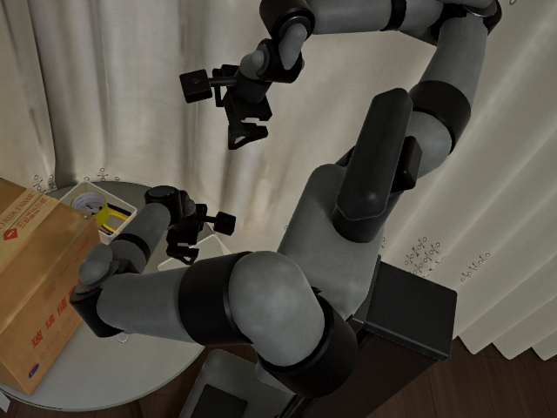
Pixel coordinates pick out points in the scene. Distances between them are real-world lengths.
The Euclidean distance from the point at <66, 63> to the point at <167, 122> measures 251 millimeters.
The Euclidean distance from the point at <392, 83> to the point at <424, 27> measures 213 millimeters.
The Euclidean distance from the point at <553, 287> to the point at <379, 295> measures 1158 millimeters.
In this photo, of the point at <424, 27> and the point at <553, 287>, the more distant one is the point at <553, 287>.
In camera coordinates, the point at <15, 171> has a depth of 1123 millimeters.
